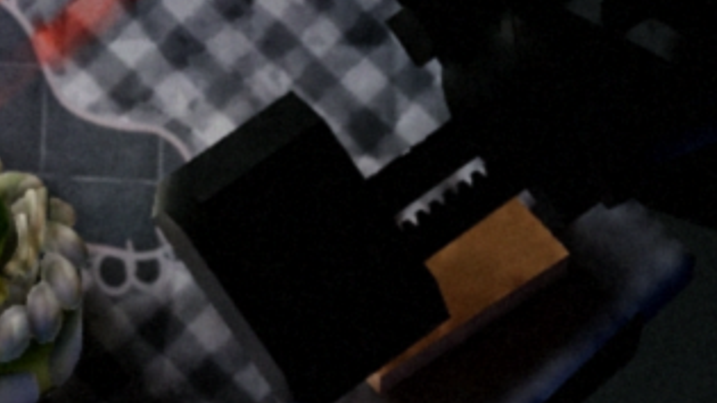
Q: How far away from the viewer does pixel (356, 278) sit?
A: That's 29.0 in.
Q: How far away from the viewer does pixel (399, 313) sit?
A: That's 29.1 in.
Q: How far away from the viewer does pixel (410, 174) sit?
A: That's 29.5 in.
